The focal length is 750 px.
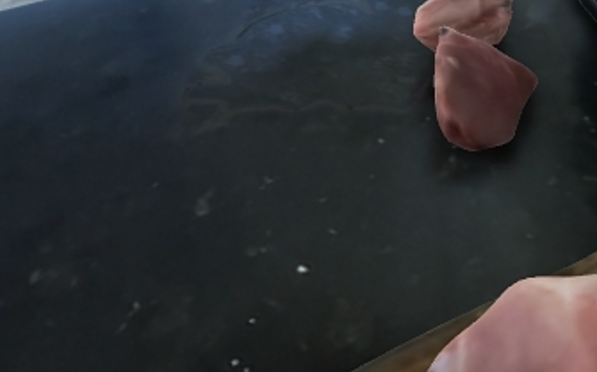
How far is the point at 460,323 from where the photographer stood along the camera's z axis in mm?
210

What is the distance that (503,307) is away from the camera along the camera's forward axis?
0.603ft

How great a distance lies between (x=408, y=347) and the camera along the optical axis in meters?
0.207

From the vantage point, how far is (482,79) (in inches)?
11.60

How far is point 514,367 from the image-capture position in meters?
0.165

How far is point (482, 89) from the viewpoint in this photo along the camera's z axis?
0.292m

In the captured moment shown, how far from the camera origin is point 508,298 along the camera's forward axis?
7.34 inches

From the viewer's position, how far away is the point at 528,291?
185 millimetres
